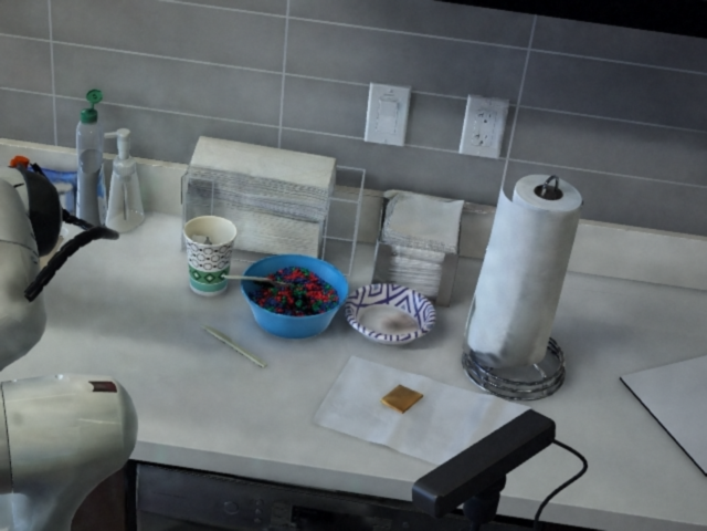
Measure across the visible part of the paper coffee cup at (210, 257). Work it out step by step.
Actual size ≈ 13.4 cm
Edges: (210, 215), (210, 296)
Size in pixels = 296 − 215 = 81 px
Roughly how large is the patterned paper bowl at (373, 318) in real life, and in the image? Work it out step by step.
Actual size ≈ 15.1 cm
Edges: (344, 314), (436, 314)
Size in pixels = 436 − 344 = 92 px
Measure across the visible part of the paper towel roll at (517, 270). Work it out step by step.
Actual size ≈ 12.2 cm
Edges: (484, 262), (563, 282)
Size in pixels = √((563 − 484)² + (282 − 262)²) = 81 px
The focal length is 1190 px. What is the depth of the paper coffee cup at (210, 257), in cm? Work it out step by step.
Depth = focal length × actual size / size in pixels = 1190 × 13.4 / 81 = 196.9 cm
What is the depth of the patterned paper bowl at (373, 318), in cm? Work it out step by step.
Depth = focal length × actual size / size in pixels = 1190 × 15.1 / 92 = 195.3 cm
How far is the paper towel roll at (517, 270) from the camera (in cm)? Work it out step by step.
Depth = focal length × actual size / size in pixels = 1190 × 12.2 / 81 = 179.2 cm
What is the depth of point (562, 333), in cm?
200.2
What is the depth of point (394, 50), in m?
1.97
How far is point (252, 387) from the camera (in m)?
1.81
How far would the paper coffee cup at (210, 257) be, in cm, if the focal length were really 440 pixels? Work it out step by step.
Depth = focal length × actual size / size in pixels = 440 × 13.4 / 81 = 72.8 cm
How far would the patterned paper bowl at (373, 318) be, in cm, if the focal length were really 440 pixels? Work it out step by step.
Depth = focal length × actual size / size in pixels = 440 × 15.1 / 92 = 72.2 cm
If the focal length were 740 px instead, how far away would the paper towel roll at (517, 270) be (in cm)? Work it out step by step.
Depth = focal length × actual size / size in pixels = 740 × 12.2 / 81 = 111.5 cm
